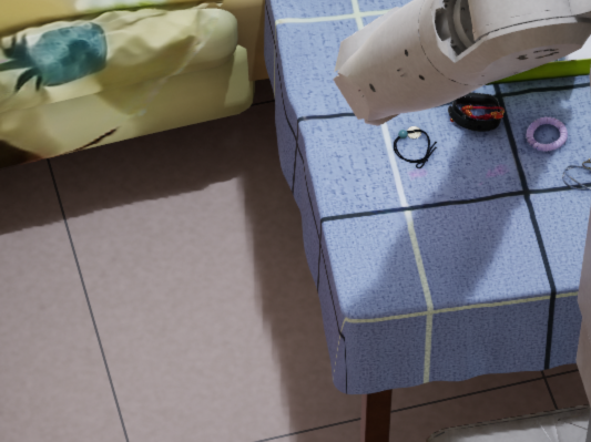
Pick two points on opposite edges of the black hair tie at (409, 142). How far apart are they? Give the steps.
Physical span ≈ 5.0 cm
Endpoints: (398, 136), (430, 155)
Apparent span = √((430 - 398)² + (155 - 136)²) = 37 px
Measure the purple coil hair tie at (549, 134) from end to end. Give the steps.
Physical span ≈ 5.3 cm
Endpoints: (526, 134), (567, 134)
Apparent span = 567 - 526 = 41 px
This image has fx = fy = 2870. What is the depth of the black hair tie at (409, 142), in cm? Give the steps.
Distance = focal length × physical span / apparent span = 2870 × 5.0 / 37 = 387.8 cm
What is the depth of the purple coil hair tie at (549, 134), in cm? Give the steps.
Distance = focal length × physical span / apparent span = 2870 × 5.3 / 41 = 371.0 cm
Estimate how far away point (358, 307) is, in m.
3.587
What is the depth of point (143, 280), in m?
4.204
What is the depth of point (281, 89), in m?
3.869
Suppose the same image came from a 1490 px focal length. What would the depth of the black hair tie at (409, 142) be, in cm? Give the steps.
Distance = focal length × physical span / apparent span = 1490 × 5.0 / 37 = 201.4 cm
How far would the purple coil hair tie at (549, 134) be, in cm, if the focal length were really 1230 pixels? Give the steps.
Distance = focal length × physical span / apparent span = 1230 × 5.3 / 41 = 159.0 cm
